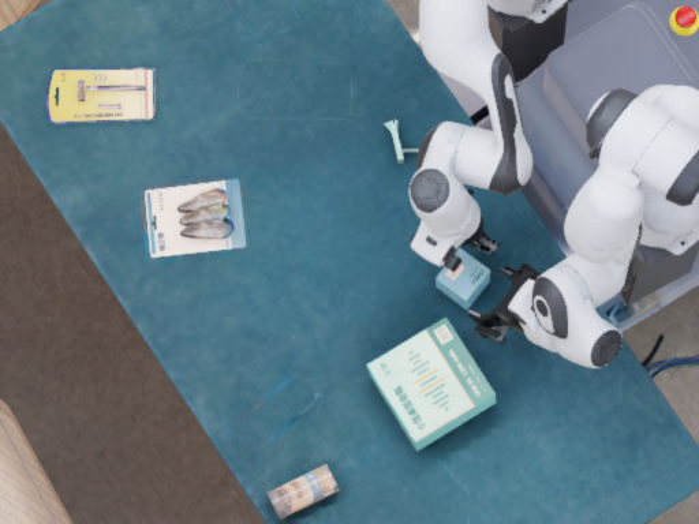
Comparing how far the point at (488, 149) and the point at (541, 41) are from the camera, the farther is the point at (541, 41).
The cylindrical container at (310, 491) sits 438 cm from the camera.
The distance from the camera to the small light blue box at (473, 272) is 442 cm.
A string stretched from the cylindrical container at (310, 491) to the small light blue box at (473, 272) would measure 48 cm.
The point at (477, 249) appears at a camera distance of 440 cm.
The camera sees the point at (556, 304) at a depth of 412 cm.
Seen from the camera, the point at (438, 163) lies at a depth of 411 cm.
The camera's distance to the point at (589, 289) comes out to 414 cm.
